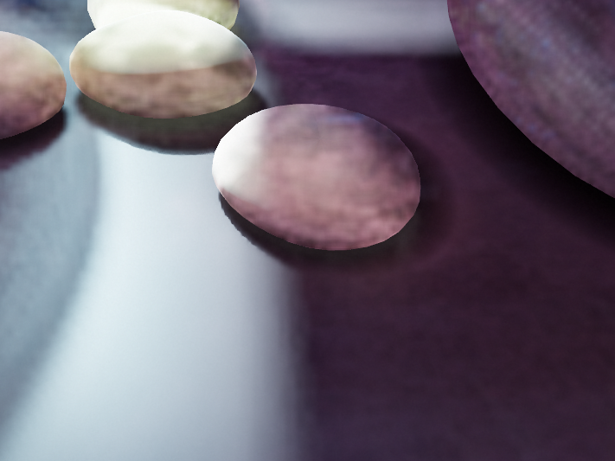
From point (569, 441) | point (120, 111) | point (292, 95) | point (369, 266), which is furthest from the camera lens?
point (292, 95)

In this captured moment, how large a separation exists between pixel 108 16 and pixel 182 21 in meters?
0.039

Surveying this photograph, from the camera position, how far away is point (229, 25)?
358mm

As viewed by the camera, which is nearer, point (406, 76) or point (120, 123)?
point (120, 123)

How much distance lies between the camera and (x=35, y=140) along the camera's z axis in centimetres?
29.8

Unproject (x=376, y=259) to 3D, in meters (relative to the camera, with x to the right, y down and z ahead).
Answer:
(0.020, 0.008, 0.261)

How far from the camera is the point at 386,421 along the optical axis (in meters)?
0.214

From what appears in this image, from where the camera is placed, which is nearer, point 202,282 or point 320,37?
point 202,282

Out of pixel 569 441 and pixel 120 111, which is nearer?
pixel 569 441

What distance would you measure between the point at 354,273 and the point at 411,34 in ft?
0.509

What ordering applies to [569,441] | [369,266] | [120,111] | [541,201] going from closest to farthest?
1. [569,441]
2. [369,266]
3. [541,201]
4. [120,111]

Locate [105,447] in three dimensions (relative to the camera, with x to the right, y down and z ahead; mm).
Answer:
(-47, 51, 203)

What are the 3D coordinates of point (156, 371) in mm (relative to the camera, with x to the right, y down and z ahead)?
(-38, 36, 222)

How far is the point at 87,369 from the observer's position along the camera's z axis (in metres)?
0.221

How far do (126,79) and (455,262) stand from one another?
12.8 centimetres

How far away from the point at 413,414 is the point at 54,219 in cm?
12.4

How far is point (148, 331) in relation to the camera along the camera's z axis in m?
0.233

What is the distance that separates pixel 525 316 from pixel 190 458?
10.2 cm

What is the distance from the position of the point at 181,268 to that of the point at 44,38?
0.151 metres

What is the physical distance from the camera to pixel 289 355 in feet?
0.751

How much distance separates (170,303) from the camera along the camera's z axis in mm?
242

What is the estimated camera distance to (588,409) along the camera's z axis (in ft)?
0.726

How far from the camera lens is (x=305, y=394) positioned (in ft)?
0.719
